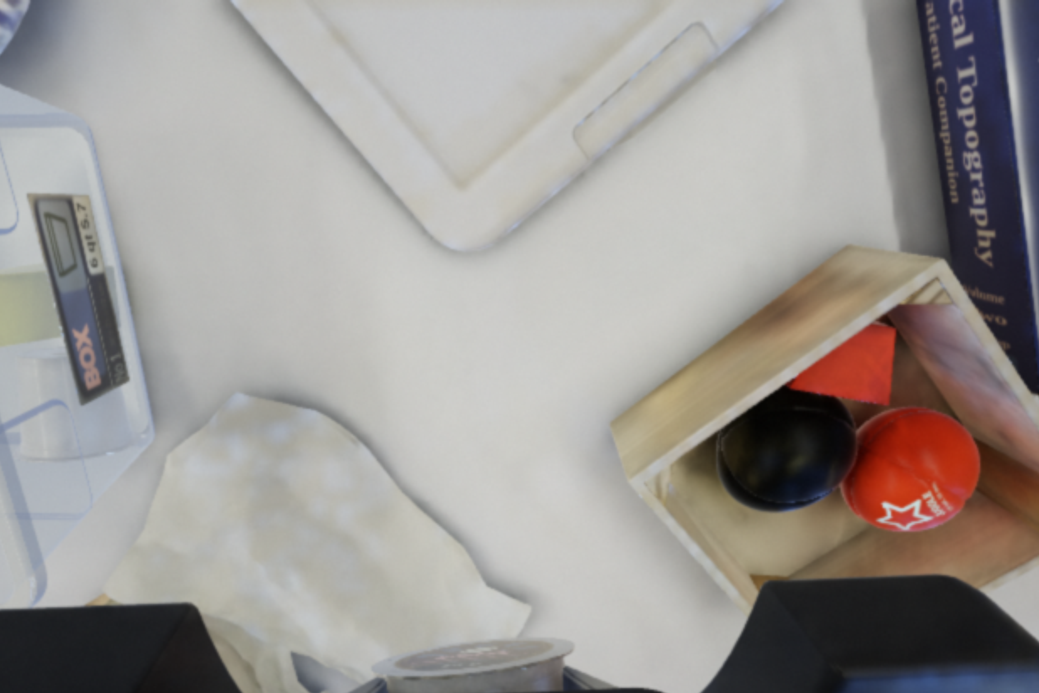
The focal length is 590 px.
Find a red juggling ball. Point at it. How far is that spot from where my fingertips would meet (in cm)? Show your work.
Where the fingertips would meet: pixel (471, 684), depth ≈ 15.3 cm
Red juggling ball: pixel (905, 473), depth ≈ 23.7 cm
Forward = object depth - fingertip depth = 23.7 - 15.3 = 8.4 cm
Right of the fingertips ≈ 17.1 cm
Down from the fingertips ≈ -4.5 cm
Straight-line distance = √(forward² + right² + down²) = √(8.4² + 17.1² + (-4.5)²) = 19.6 cm
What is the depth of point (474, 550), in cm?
32.1
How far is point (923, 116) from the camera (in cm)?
23.9
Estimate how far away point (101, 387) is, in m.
0.26
